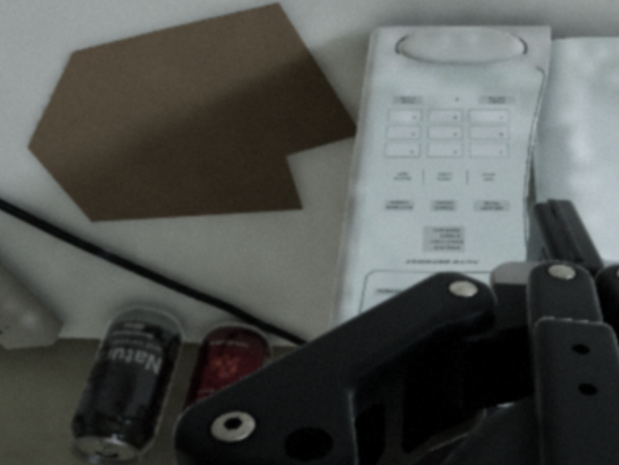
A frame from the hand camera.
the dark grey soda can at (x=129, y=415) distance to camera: 590 millimetres.
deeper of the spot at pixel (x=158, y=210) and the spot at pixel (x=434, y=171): The spot at pixel (x=158, y=210).
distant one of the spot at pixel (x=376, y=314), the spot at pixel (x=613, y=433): The spot at pixel (x=376, y=314).
